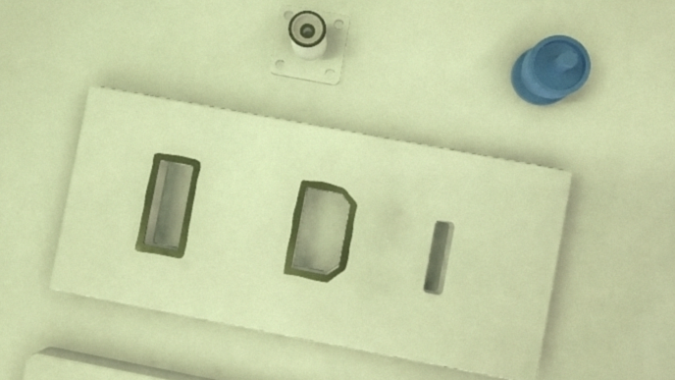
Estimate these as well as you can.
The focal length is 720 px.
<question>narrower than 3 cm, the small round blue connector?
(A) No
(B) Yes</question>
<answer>B</answer>
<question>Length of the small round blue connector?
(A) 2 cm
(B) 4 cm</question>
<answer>A</answer>
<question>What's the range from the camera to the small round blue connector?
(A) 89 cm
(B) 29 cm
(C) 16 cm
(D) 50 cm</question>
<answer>C</answer>
